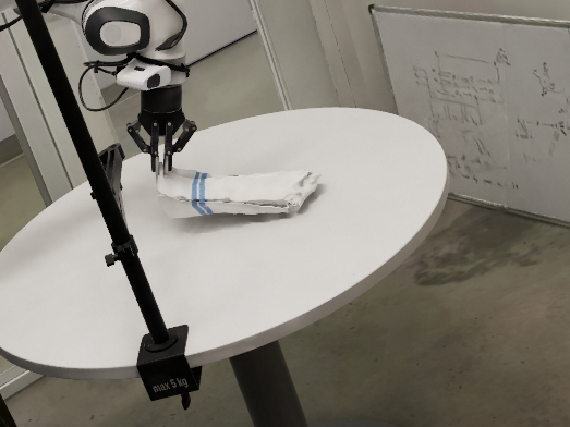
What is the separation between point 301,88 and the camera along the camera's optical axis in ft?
12.122

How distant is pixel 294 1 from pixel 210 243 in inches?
62.51

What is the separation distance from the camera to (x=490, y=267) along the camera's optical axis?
10.568 ft

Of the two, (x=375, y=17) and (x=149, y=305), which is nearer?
(x=149, y=305)

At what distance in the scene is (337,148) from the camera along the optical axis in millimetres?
2386

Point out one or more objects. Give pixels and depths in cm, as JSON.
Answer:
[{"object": "black pole", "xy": [75, 122], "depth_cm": 174.0}, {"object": "white towel", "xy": [184, 193], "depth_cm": 220.0}]

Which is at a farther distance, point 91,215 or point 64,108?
point 91,215

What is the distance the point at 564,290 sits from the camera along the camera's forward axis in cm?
303.3

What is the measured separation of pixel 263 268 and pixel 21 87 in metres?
1.371

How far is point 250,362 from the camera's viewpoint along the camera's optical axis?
2356 millimetres

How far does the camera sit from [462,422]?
2701 mm

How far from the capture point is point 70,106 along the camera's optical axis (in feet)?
5.672

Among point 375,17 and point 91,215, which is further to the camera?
point 375,17

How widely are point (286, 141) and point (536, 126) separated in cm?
98.7

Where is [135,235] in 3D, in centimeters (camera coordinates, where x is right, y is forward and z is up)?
(-28.0, 230.7, -4.2)

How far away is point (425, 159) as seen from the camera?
7.315 ft

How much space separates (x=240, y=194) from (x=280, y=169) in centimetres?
20.9

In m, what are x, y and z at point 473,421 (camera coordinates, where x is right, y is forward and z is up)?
(0.402, 2.694, -0.443)
